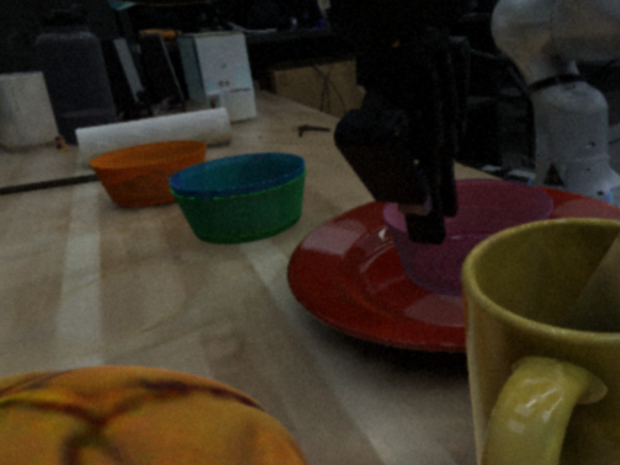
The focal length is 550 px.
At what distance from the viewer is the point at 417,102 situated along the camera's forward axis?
10.20 inches

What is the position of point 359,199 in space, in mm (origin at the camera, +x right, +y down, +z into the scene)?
(56, -35, 577)

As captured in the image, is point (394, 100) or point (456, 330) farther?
point (456, 330)

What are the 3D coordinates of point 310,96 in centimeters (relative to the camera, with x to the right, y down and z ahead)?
(1.8, -48.4, 197.5)

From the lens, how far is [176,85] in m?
1.273

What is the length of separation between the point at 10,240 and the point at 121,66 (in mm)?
668

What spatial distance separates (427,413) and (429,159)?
0.126m

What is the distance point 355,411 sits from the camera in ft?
0.919

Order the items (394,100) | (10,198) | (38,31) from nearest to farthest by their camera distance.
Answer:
(394,100), (10,198), (38,31)

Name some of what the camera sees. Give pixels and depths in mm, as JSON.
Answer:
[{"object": "dark container", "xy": [68, 80], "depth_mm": 1003}, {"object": "blue green bowl", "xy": [208, 180], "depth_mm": 580}, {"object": "white canister", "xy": [22, 116], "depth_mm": 1034}]

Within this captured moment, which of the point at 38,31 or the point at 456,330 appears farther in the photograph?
the point at 38,31

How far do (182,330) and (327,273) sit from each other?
0.319ft

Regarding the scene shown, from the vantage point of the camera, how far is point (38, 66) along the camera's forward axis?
158.0 centimetres

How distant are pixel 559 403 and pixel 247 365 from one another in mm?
235

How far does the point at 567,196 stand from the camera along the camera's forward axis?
43.1 cm

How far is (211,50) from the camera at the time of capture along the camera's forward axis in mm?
1304

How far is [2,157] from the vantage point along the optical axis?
3.335 ft

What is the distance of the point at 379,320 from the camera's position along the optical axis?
0.317 meters
